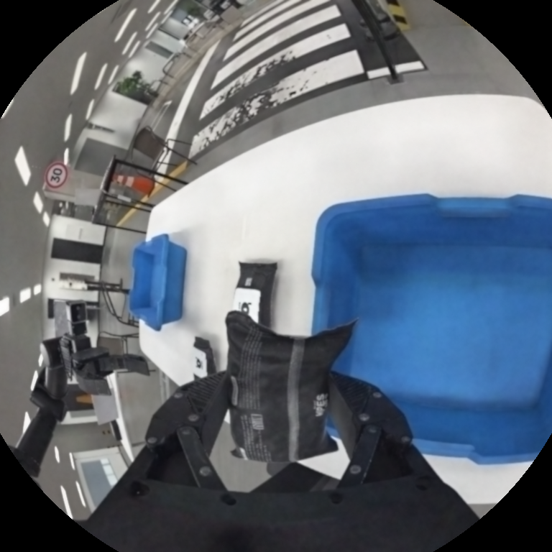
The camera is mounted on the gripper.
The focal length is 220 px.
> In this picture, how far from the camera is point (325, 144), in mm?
Around 305 millimetres.
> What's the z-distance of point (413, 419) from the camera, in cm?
16.7 centimetres from the camera.
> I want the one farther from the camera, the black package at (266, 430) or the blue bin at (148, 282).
The blue bin, it's more distant.
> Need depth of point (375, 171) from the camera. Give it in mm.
Roughly 254 millimetres from the viewpoint.
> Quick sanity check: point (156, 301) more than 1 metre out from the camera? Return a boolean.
false
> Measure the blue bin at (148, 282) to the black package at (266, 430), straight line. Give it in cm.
Close to 72.3 centimetres.
